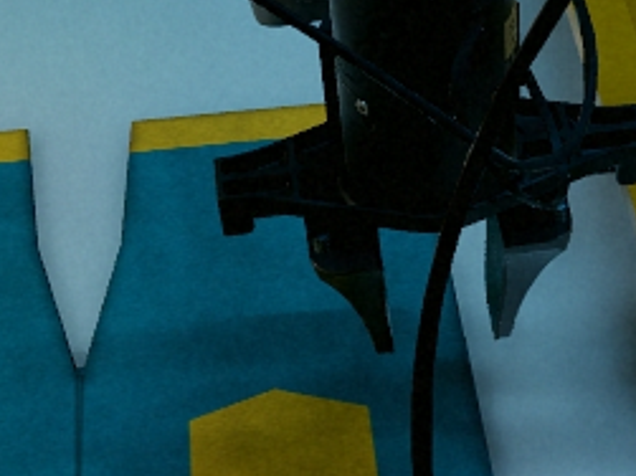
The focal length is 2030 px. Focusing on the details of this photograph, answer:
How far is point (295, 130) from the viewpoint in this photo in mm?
877

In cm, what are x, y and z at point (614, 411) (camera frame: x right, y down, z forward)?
(10.8, 6.3, 74.2)

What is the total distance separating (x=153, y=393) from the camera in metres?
0.76

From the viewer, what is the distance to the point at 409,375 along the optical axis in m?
0.76

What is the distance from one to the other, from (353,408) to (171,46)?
262mm

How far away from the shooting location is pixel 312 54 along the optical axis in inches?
36.62

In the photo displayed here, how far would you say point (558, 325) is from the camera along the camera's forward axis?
78.0 centimetres

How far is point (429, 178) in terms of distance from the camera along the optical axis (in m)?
0.65

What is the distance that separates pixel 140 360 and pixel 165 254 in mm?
63

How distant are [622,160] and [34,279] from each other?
0.26 meters

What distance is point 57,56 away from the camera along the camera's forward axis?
941 millimetres

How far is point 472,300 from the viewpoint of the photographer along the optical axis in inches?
31.24

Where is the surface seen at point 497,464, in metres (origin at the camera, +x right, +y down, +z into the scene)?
(0.064, 0.081, 0.725)

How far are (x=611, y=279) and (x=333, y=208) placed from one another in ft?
0.56

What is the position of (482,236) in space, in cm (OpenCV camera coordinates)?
(6.6, -0.1, 82.3)

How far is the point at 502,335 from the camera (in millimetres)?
741

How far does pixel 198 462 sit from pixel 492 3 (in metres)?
0.21

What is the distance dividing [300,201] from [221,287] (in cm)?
13.7
